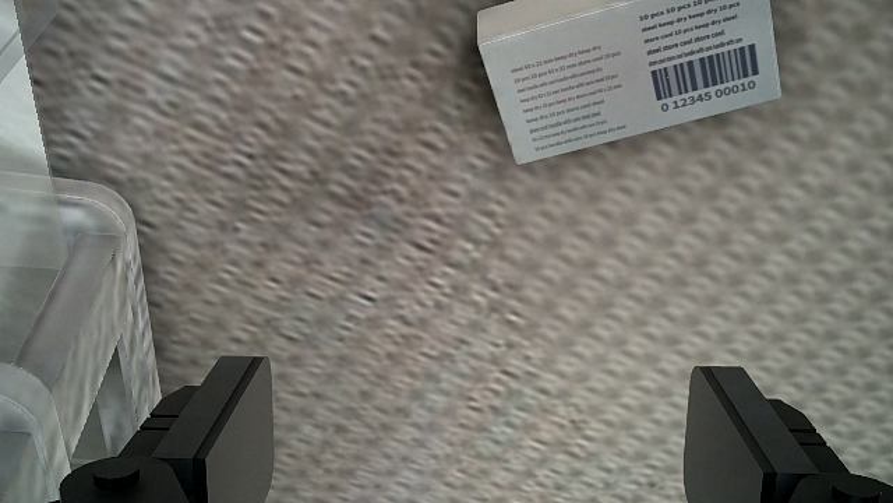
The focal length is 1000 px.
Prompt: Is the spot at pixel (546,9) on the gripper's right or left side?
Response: right

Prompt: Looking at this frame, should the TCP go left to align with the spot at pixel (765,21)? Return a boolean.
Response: False

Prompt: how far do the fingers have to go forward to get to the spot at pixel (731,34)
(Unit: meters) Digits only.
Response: 0.057

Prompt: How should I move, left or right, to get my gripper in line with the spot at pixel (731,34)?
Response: right

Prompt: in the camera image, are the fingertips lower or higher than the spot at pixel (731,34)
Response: Lower

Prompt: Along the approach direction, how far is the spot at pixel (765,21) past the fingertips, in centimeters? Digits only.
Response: 5.6

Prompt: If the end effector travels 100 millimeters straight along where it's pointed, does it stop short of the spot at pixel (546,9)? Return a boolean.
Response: False

